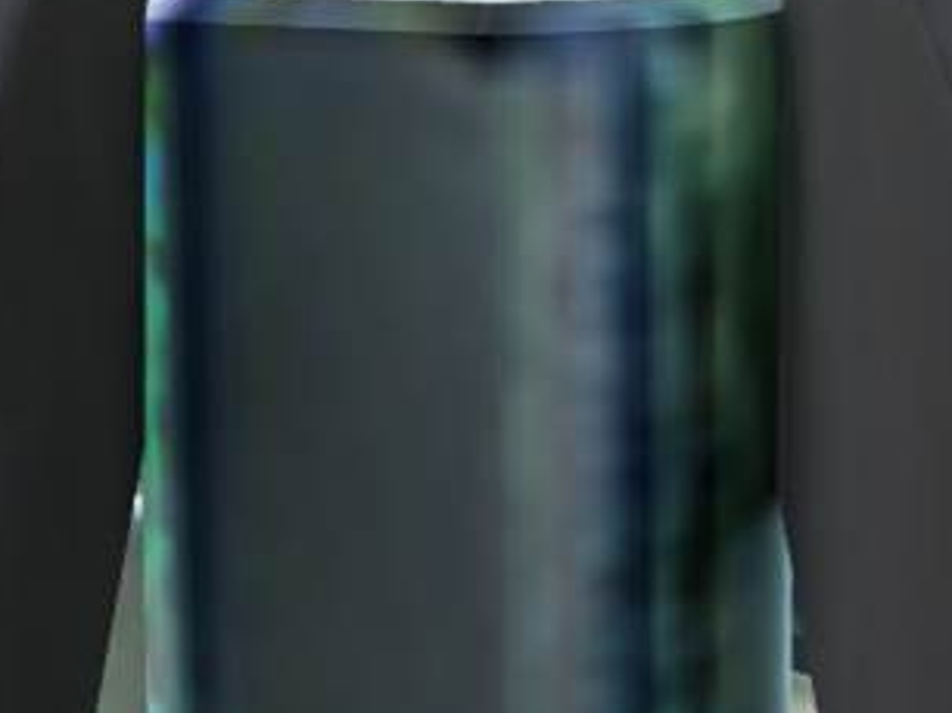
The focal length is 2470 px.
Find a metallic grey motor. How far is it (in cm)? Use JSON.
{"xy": [527, 698], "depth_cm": 6.7}
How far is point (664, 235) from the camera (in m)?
0.067
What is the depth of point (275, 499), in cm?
7.1
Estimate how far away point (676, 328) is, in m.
0.068
